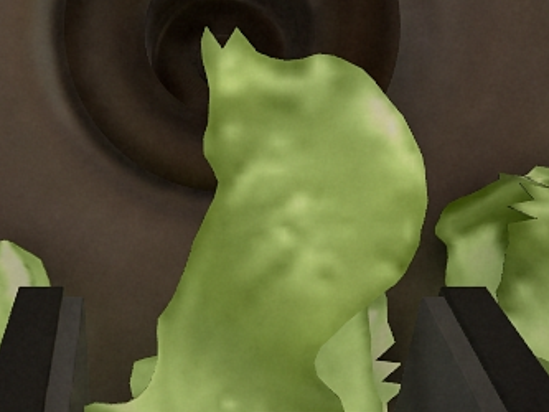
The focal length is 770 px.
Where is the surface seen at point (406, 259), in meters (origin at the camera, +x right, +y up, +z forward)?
(0.018, -0.008, 0.114)

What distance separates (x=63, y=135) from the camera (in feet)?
0.576

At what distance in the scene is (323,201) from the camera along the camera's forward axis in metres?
0.115

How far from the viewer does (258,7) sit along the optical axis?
0.725 ft

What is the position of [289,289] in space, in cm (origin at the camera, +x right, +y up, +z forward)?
(0.2, -1.2, 11.1)

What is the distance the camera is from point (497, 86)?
0.189 meters

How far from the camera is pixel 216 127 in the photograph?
0.105 metres

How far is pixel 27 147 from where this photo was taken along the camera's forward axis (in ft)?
0.568

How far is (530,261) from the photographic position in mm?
151

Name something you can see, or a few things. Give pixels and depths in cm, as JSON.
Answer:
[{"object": "lettuce leaf", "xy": [274, 262], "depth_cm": 11.1}]

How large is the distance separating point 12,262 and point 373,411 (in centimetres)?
7.8

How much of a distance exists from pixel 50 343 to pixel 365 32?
123 millimetres

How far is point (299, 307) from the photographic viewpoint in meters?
0.111
